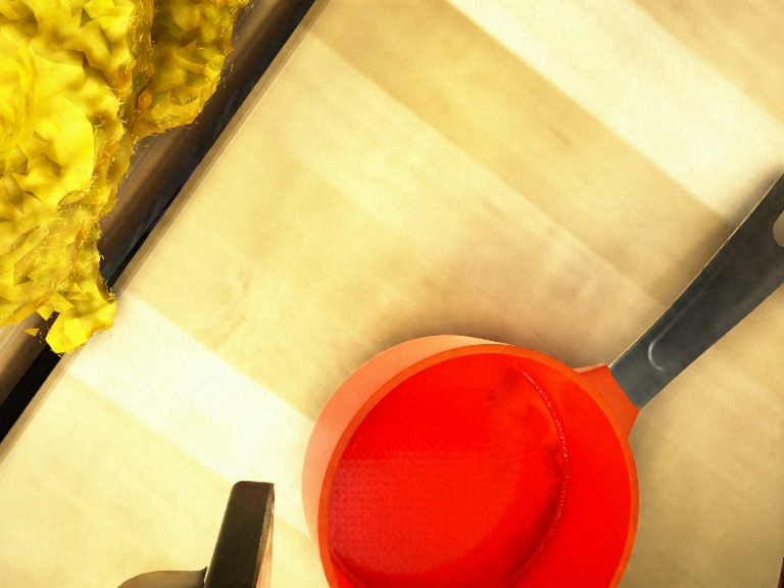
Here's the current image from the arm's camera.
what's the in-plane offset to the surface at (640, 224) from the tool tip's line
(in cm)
4.1 centimetres to the right and 4.6 centimetres up

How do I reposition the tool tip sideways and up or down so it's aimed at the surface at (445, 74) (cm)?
0.8 centimetres to the left and 8.2 centimetres up

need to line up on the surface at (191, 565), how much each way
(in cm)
7.5 centimetres to the left and 4.5 centimetres down

